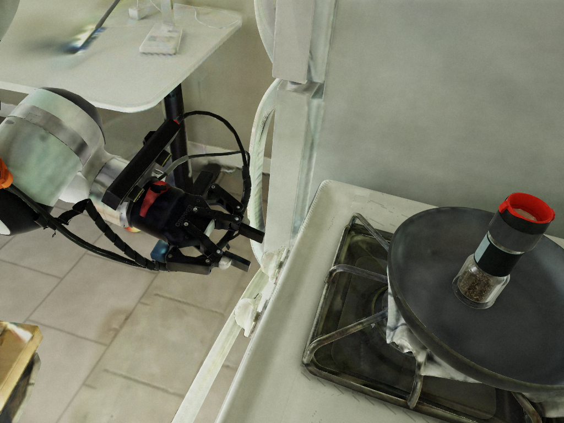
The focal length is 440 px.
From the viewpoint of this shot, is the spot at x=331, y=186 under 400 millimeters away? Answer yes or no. No.
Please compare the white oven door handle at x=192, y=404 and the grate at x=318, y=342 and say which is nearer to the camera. The grate.
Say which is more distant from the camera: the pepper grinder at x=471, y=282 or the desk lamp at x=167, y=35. The desk lamp.
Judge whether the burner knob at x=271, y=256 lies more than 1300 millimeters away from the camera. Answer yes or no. No.
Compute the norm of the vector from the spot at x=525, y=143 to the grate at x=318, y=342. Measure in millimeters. 364 millimeters.
